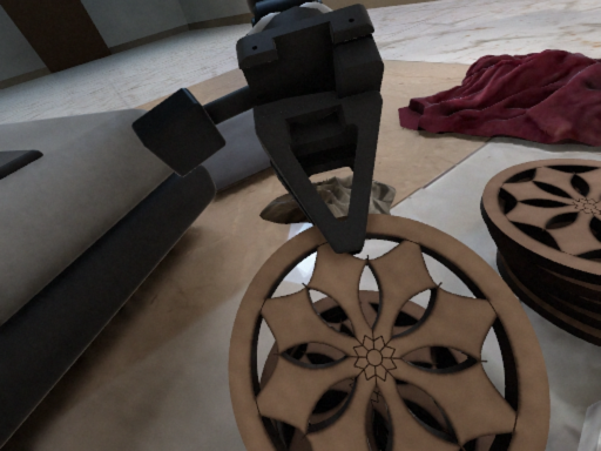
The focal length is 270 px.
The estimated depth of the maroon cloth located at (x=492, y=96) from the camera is 484 mm.
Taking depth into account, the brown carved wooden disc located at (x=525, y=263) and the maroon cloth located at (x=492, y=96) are 430 mm apart.
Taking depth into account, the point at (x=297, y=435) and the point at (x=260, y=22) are 253 mm apart.
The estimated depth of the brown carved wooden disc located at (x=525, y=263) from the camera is 194 mm.
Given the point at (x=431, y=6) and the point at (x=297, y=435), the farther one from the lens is the point at (x=431, y=6).
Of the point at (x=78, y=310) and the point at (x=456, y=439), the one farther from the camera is the point at (x=78, y=310).
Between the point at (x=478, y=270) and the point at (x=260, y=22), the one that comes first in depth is the point at (x=478, y=270).
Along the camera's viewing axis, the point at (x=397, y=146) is 501 mm out.
